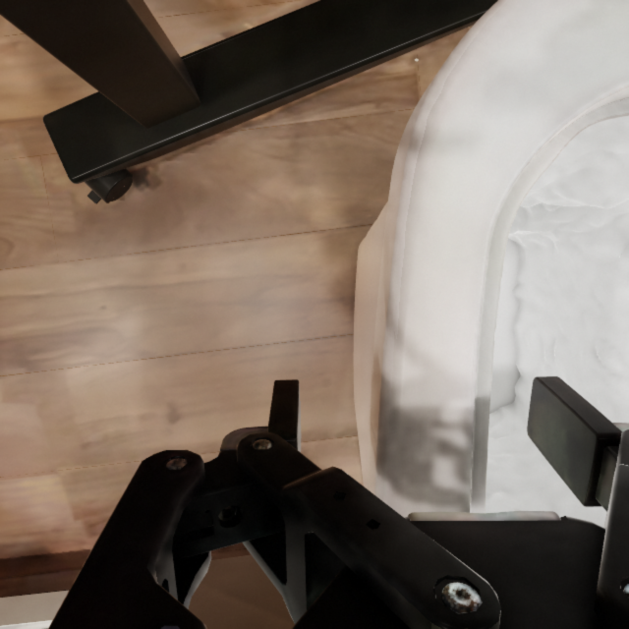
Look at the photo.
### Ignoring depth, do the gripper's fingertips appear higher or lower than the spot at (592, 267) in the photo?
In the photo, the gripper's fingertips appear lower than the spot at (592, 267).

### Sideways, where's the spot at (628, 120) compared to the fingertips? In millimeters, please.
122 mm to the right to line up with the spot at (628, 120).

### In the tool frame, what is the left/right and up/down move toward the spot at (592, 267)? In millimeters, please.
In the gripper frame, pointing the fingers straight at the spot at (592, 267) calls for a shift of 260 mm to the right and 26 mm down.

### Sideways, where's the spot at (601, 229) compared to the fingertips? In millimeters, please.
248 mm to the right to line up with the spot at (601, 229).

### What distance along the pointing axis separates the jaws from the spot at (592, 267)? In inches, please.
14.0 in forward.

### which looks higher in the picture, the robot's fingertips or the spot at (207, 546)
The robot's fingertips are higher in the picture.

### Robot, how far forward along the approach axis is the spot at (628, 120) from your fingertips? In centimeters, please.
Around 10.5 cm to go.

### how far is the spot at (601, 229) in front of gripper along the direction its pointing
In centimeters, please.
About 32.9 cm.

